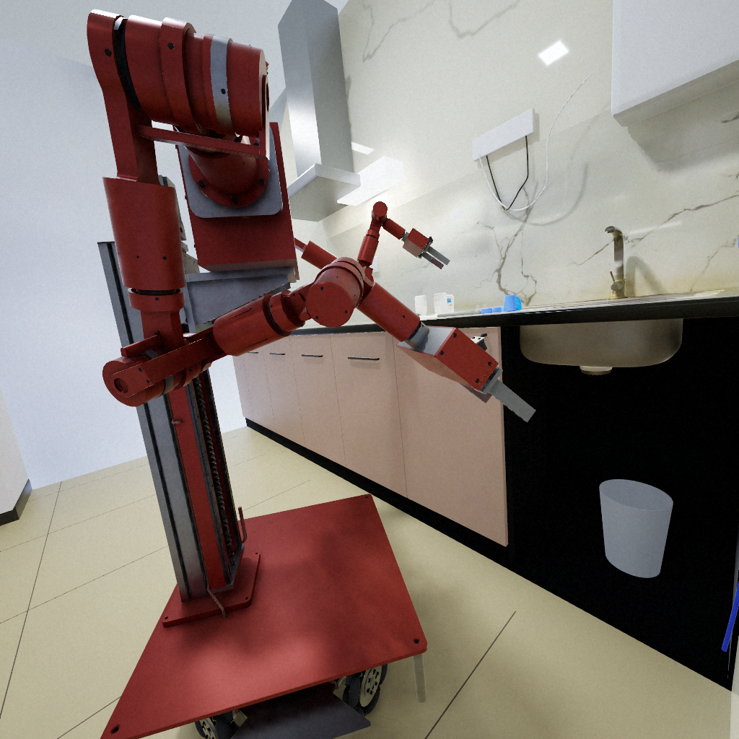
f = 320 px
Need to know if the metal tap near (620, 243) is further from the camera than pixel (574, 344). -> Yes.
Can you measure pixel (484, 385) to the metal tap near (620, 243) in cm? -> 113.1
Give the depth of pixel (484, 385) relative to the camera. Measure in cm. -> 39.3
What distance is pixel (174, 247) from the camera at in cm? -> 37.6
depth of pixel (139, 589)
Measure in cm. -> 117.7
